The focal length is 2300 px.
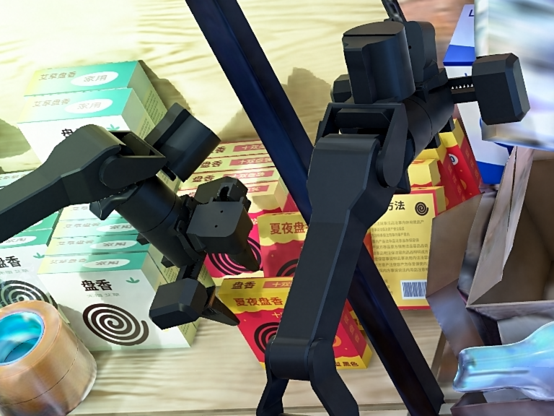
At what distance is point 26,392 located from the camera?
2.66m

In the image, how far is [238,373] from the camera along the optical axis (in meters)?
2.63

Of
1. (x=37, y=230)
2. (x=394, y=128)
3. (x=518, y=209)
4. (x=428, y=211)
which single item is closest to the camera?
(x=394, y=128)

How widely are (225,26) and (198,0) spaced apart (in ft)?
0.12

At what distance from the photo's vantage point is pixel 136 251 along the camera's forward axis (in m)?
2.63

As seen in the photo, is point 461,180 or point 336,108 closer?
point 336,108

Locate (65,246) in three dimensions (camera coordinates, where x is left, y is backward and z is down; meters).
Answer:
(0.247, -2.685, 0.045)

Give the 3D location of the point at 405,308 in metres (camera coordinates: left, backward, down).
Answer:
(-0.143, -2.579, 0.112)

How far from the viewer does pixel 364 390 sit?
253.6 cm

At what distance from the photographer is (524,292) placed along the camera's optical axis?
2477 mm

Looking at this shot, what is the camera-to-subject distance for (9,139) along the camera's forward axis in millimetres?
2824

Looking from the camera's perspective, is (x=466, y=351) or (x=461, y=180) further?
(x=461, y=180)

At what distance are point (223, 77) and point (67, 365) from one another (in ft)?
1.25

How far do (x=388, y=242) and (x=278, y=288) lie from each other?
15.1 centimetres

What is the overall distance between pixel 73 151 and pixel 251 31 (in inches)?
12.49

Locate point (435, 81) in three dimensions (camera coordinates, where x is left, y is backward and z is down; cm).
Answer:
(-14.6, -211.9, -11.6)

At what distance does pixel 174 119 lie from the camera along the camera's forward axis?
2.42 metres

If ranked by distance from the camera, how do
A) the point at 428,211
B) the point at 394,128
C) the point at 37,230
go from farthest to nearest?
the point at 37,230
the point at 428,211
the point at 394,128

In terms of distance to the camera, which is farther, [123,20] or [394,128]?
[123,20]

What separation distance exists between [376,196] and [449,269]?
0.44 m

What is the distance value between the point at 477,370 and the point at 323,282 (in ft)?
1.25

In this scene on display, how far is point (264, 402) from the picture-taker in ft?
6.50

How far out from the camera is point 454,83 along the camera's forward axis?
84.70 inches
